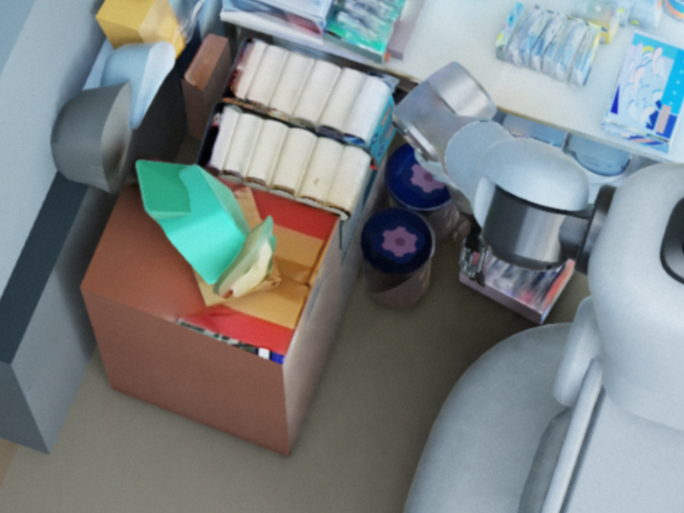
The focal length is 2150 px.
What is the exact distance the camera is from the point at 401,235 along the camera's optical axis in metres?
3.171

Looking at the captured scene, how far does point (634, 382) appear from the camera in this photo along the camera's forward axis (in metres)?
2.454

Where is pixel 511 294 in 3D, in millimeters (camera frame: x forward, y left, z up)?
(3242, -255, -57)

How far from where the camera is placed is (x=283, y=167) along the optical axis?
9.528 feet

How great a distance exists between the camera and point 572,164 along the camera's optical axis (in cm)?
234.5

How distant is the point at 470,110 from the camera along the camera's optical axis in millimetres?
2645

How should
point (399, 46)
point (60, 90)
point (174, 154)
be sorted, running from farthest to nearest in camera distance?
1. point (174, 154)
2. point (399, 46)
3. point (60, 90)

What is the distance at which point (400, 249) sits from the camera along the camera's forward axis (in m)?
3.163

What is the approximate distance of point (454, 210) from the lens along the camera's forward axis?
10.755ft

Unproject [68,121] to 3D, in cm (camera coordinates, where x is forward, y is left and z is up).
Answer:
(281.9, 35.9, 17.8)

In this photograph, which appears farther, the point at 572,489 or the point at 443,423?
the point at 443,423

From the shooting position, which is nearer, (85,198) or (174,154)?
(85,198)

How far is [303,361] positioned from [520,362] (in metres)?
0.303

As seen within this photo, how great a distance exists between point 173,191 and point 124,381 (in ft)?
1.668

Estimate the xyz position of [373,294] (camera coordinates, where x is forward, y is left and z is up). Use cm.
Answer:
(326.7, -4.9, -5.7)

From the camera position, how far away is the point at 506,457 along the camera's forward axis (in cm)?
294.1

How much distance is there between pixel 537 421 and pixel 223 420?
48.8 centimetres

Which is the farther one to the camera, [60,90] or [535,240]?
[60,90]

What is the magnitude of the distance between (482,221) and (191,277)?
1.908 feet

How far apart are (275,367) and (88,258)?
0.374 metres

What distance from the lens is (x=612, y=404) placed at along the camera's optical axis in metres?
2.639

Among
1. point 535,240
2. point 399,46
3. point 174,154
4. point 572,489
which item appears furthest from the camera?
point 174,154

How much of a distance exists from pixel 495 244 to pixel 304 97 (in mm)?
682
